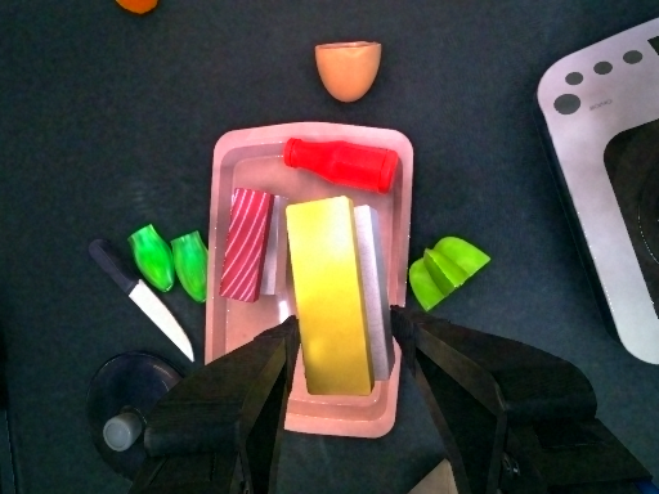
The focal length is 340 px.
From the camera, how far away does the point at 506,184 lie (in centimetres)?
22.6

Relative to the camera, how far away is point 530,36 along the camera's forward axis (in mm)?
219

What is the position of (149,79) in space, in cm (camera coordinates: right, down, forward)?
(-15.0, -14.0, 28.0)

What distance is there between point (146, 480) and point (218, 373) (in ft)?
0.089

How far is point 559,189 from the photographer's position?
0.202 meters

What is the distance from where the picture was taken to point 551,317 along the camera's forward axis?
22.3 cm

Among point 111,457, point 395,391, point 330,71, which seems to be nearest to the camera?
point 330,71

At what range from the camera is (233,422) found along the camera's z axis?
70 millimetres

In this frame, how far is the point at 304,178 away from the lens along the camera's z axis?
0.252m

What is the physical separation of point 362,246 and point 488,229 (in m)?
0.135

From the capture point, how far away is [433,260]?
0.653 ft

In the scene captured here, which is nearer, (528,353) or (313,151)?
(528,353)

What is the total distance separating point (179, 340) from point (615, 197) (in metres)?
0.311

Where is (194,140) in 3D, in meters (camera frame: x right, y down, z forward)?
(-0.110, -0.087, 0.273)

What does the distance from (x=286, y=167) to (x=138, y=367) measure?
8.07 inches

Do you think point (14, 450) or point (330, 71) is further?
point (14, 450)

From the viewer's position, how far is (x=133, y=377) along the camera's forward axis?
0.277 m
